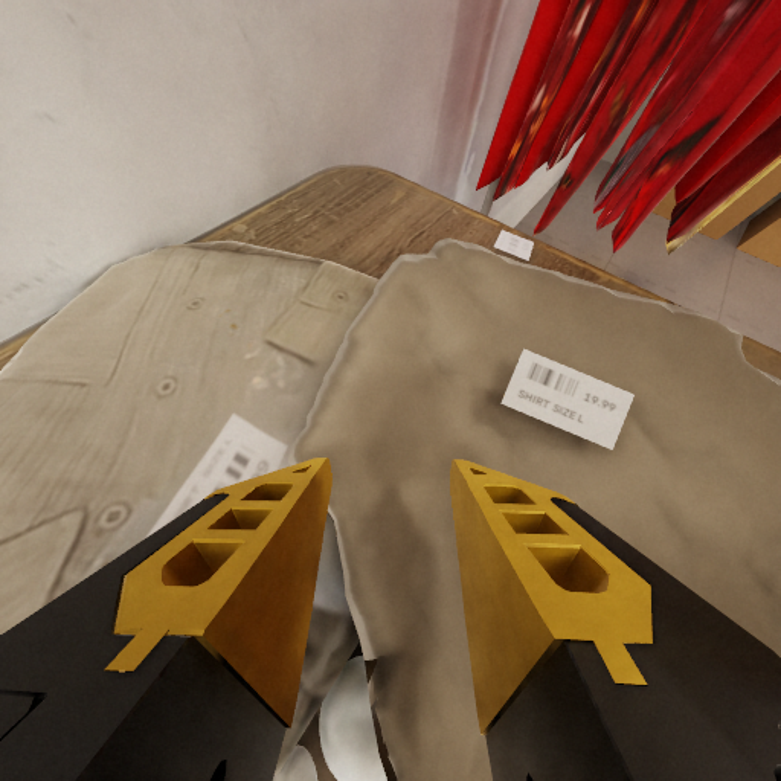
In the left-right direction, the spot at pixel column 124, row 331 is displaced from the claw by 19.8cm to the left.
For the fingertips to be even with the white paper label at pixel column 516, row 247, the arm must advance 23.4cm.
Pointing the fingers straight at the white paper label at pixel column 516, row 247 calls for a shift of 13.2cm to the right and 8.9cm up.
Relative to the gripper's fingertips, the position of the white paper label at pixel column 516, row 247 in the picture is higher.
